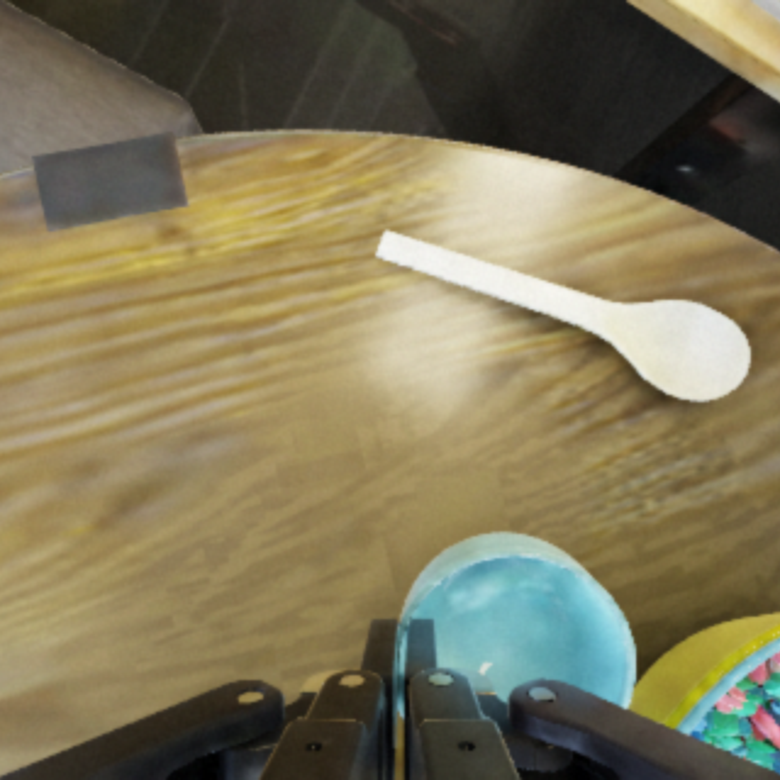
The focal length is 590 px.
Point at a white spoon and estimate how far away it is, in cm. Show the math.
Location: (703, 361)
Endpoints: (378, 247), (747, 370)
Apparent size = √((747 − 378)² + (370 − 247)²) = 389 px
Real size ≈ 14.7 cm
Depth = focal length × real size ÷ apparent size = 590 × 14.7 ÷ 389 = 22.3 cm
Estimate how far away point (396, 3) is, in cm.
129.2
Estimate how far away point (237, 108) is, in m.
1.251
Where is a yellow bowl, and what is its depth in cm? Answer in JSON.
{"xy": [715, 656], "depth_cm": 17.2}
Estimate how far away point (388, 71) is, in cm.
128.6
